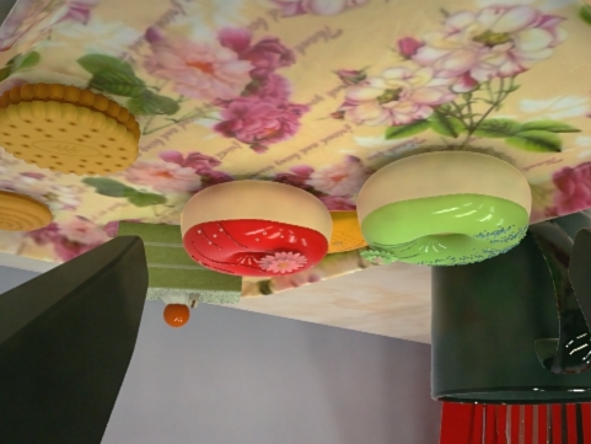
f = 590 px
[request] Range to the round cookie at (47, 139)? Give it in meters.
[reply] 0.201 meters.
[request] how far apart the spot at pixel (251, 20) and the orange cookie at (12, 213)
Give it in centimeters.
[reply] 17.2 centimeters.
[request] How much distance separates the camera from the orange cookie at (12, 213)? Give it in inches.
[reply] 10.9 inches.
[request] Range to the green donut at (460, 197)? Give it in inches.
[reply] 8.4 inches.
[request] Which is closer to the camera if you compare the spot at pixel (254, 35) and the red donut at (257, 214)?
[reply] The spot at pixel (254, 35).
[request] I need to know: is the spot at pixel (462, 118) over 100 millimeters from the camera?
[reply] Yes.
